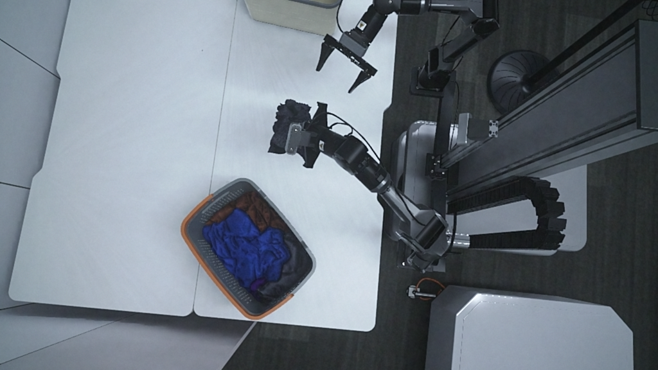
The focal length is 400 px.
What's the camera depth reading for the gray towel at (268,294)? Give it in metres. about 1.29 m
Please determine how far apart the gray perforated plastic basket at (231,290) and the blue towel at (259,251) are. Give it in metres. about 0.17 m
In this photo, does the blue towel at (259,251) lie less than 0.96 m from the point the shot was taken from? no
Relative to the camera, is the spot at (222,115) nearer than the gray perforated plastic basket at (231,290)? no
Depth estimate for the brown towel at (259,208), please. Give it in metres. about 1.32 m
Where along the depth axis is the spot at (449,11), counting from the camera? Give it in metres. about 0.98 m
